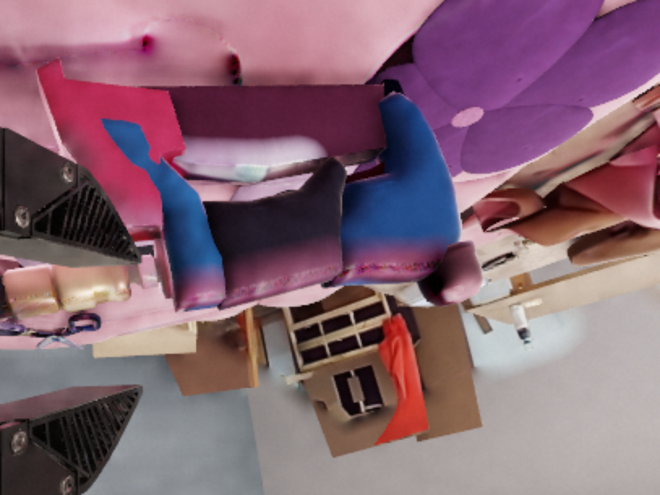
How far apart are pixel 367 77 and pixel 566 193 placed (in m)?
0.634

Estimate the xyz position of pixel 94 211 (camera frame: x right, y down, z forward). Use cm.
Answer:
(-7.2, -1.0, 15.9)

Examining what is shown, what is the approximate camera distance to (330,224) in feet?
0.843

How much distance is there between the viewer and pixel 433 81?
0.343 metres

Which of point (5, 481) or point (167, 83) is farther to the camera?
point (167, 83)

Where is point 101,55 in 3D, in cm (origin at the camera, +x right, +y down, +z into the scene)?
(-11.1, -9.2, 25.8)

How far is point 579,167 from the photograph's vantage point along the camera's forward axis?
80.0 cm

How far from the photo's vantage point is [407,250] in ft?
0.896

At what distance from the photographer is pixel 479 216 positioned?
831 mm

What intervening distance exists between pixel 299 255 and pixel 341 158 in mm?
79

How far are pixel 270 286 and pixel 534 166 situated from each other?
0.626 meters

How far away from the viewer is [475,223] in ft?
2.950

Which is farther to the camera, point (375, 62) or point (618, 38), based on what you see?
point (618, 38)

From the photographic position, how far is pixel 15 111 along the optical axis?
27.7 cm

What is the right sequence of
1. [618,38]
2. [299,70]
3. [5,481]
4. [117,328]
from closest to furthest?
[5,481] → [299,70] → [618,38] → [117,328]

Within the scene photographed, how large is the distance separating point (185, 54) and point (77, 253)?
0.150 meters

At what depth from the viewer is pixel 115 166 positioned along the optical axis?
228mm
